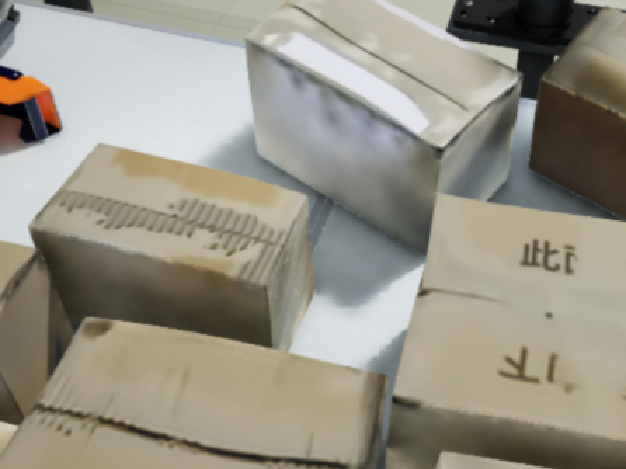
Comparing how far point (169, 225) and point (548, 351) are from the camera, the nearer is point (548, 351).
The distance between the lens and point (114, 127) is 105 cm.
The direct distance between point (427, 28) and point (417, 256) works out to 21 cm.
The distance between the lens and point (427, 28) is 92 cm.
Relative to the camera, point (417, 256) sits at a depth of 92 cm.
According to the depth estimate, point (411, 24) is 92 cm from the camera.
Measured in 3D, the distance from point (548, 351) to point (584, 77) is 33 cm.
